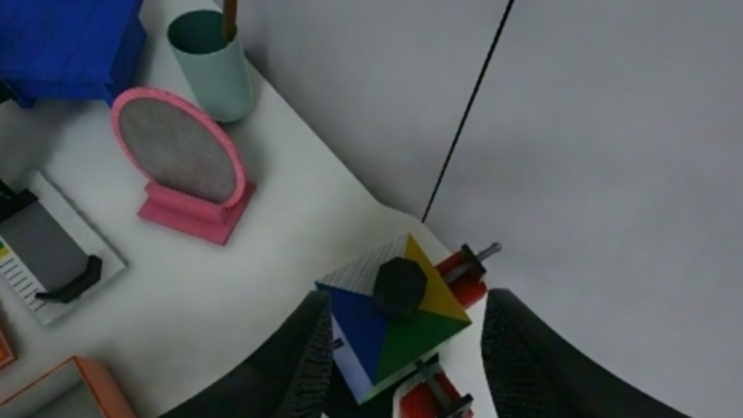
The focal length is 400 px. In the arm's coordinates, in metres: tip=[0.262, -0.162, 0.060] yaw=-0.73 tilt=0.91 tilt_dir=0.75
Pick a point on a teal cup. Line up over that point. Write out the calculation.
Teal cup: pixel (219, 92)
Where the gripper would land: (381, 362)
Offset right in the image: about -0.176 m
Offset up in the image: about 0.306 m
Image right, in the arm's axes = (cos(yaw), sin(yaw)) = (cos(-0.73), sin(-0.73)) = (0.745, -0.667)
Image up, in the arm's axes = (-sin(yaw), cos(yaw)) = (0.667, 0.745)
Move = offset right * image right + offset up * image up = -0.176 * (0.745, -0.667) + 0.306 * (0.667, 0.745) = (0.073, 0.345) m
New position = tip + move = (0.262, -0.162) + (0.073, 0.345) = (0.335, 0.183) m
Distance to move = sqrt(0.073^2 + 0.345^2) = 0.353 m
Lined up already (within 0.02 m)? 0.353 >= 0.02, so no
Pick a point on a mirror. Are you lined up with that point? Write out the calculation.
Mirror: pixel (174, 144)
Where the gripper would land: (381, 362)
Offset right in the image: about -0.190 m
Offset up in the image: about 0.207 m
Image right, in the arm's axes = (cos(yaw), sin(yaw)) = (cos(-0.73), sin(-0.73)) = (0.745, -0.667)
Image up, in the arm's axes = (-sin(yaw), cos(yaw)) = (0.667, 0.745)
Move = offset right * image right + offset up * image up = -0.190 * (0.745, -0.667) + 0.207 * (0.667, 0.745) = (-0.003, 0.281) m
New position = tip + move = (0.262, -0.162) + (-0.003, 0.281) = (0.259, 0.119) m
Distance to move = sqrt((-0.003)^2 + 0.281^2) = 0.281 m
Lined up (within 0.02 m)? 0.281 >= 0.02, so no
